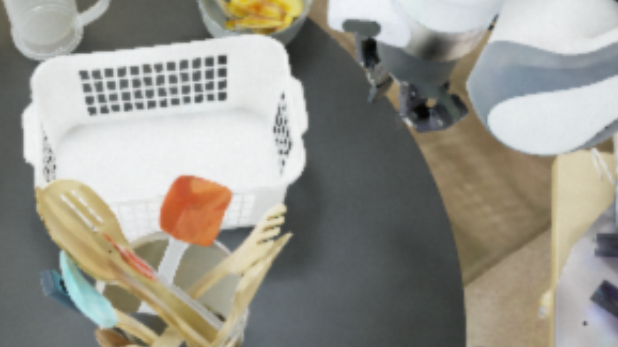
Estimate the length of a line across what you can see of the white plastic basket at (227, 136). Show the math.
True span ≈ 30.1 cm
Edge pixels: (23, 156), (307, 123)
Apparent span = √((307 - 23)² + (156 - 123)²) = 286 px
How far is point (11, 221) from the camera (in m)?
1.136
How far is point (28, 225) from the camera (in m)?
1.133
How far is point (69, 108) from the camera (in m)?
1.158
